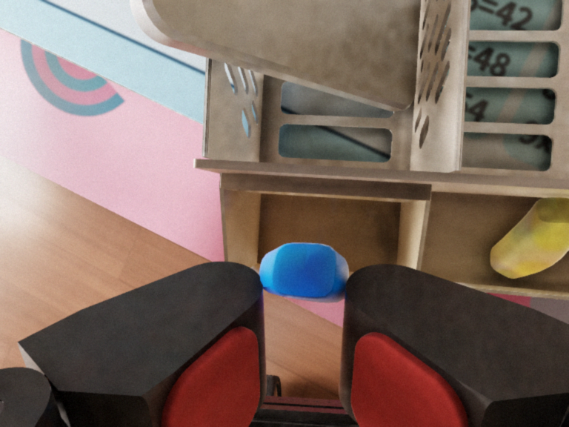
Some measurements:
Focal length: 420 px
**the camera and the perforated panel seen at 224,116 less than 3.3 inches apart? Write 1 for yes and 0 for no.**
0

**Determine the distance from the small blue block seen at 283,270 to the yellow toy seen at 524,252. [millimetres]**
About 140 millimetres.

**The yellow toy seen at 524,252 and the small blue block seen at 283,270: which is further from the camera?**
The yellow toy is further away.

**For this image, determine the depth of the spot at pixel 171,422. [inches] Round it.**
Depth: 3 inches.

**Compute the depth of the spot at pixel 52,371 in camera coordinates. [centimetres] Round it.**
Its depth is about 9 centimetres.

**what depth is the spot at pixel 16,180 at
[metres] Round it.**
I'd estimate 1.11 metres.

